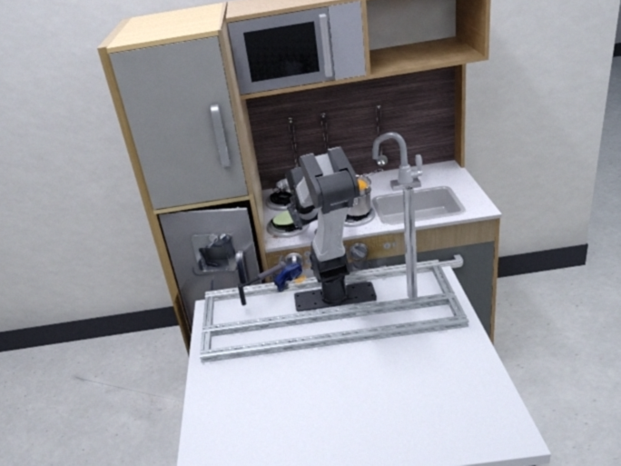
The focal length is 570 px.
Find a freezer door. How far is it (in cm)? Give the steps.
Pixel: (187, 112)
Edges: (163, 44), (193, 203)
Size in the image = √((193 − 163)² + (203 − 44)²) = 162 px
Physical size ≈ 42.4 cm
Depth = focal length × physical size / size in the image = 570 × 42.4 / 162 = 149.2 cm
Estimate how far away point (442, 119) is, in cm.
186.5
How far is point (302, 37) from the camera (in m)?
1.48
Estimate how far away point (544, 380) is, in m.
1.84
